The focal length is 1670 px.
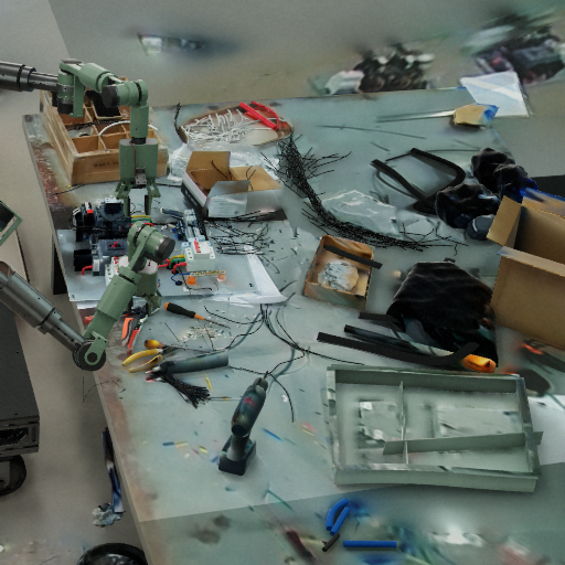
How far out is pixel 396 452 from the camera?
4.017m

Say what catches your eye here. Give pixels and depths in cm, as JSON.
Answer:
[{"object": "white paper sheet", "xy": [262, 296], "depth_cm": 448.3}, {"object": "metal enclosure", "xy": [425, 434], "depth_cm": 409.5}]

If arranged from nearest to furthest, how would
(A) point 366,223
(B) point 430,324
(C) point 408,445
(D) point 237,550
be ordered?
(D) point 237,550
(C) point 408,445
(B) point 430,324
(A) point 366,223

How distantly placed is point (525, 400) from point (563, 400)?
0.154 metres

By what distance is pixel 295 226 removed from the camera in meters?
4.761

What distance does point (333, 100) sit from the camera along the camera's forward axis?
209.99 inches

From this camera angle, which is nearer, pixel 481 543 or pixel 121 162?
pixel 481 543

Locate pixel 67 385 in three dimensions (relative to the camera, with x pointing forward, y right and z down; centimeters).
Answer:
(509.0, -65.3, 31.4)

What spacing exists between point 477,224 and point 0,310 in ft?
4.526

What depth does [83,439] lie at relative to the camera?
16.103 ft

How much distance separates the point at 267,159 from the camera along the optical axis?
195.18 inches

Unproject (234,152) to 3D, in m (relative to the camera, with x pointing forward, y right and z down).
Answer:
(5.005, -0.144, -0.388)

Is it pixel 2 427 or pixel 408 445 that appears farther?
pixel 2 427

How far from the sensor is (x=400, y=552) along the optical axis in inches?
149.21

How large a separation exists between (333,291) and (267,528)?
864mm

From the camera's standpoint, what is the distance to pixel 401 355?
4.335m

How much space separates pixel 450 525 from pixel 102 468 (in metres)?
1.314

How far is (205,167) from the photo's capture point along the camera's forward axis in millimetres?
4790
